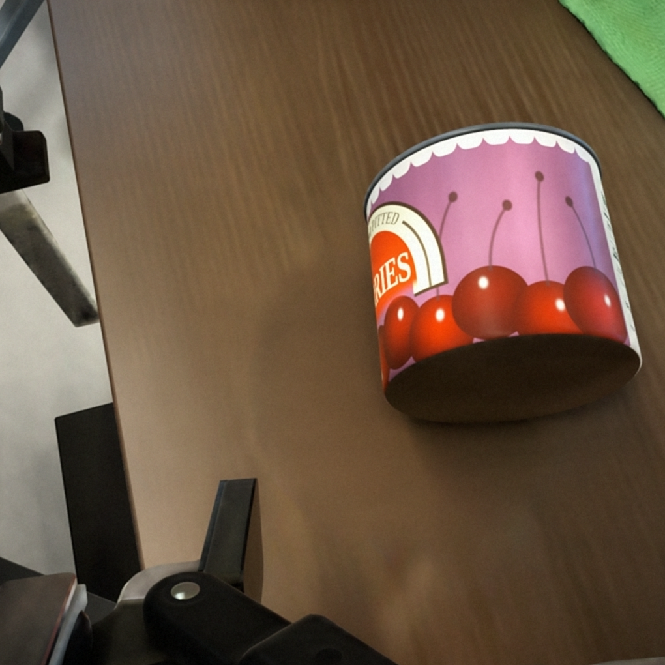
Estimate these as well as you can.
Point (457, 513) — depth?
around 21.4 cm
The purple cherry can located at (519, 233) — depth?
around 17.6 cm
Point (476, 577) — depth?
around 20.7 cm
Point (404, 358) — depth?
around 18.1 cm
